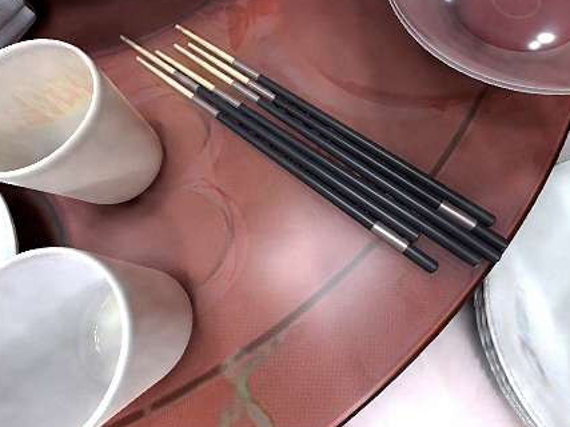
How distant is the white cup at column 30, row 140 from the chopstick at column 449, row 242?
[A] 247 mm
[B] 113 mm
[A] 247 mm
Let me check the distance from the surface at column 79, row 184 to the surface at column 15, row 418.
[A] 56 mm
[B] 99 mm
[B] 99 mm
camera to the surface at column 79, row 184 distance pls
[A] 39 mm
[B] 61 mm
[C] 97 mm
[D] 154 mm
[D] 154 mm
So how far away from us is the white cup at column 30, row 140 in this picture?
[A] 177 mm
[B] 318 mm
[A] 177 mm
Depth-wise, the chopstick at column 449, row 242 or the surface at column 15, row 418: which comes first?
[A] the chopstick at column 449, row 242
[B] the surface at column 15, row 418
[B] the surface at column 15, row 418
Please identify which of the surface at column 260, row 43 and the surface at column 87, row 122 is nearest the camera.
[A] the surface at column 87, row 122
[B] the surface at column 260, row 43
[A] the surface at column 87, row 122
